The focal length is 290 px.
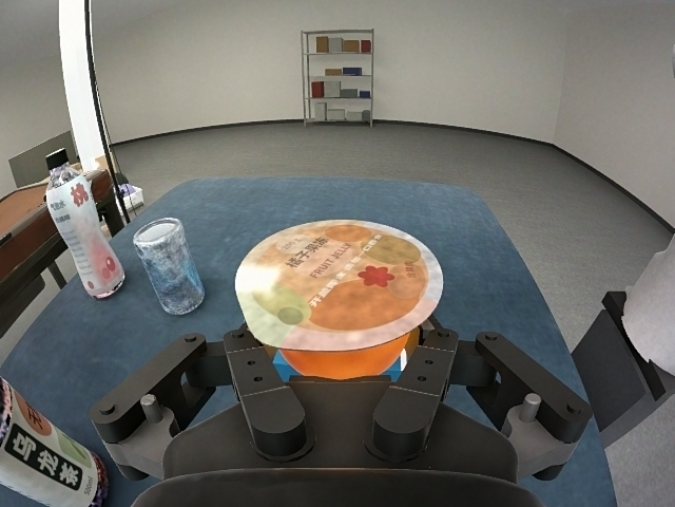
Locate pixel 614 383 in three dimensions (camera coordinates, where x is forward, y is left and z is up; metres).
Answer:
(0.227, -0.351, -0.165)

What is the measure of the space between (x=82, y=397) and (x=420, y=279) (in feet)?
1.080

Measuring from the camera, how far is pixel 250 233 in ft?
1.448

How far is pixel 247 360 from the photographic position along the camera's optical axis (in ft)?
0.262

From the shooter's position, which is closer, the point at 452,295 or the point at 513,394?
the point at 513,394

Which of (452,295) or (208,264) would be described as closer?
(452,295)

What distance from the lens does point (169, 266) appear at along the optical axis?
26.3 cm

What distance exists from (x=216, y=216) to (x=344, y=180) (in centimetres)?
28.0

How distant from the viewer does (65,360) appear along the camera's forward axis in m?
0.222

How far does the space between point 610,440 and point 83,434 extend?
2.307 feet

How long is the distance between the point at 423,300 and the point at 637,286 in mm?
392

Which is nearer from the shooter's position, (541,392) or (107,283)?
(541,392)

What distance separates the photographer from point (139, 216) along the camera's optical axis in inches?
20.33

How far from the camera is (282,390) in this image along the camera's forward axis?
2.49 inches

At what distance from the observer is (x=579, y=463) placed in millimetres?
140

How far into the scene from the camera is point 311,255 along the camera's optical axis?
134 mm

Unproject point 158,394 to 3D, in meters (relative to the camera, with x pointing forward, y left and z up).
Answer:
(0.070, 0.054, -0.043)
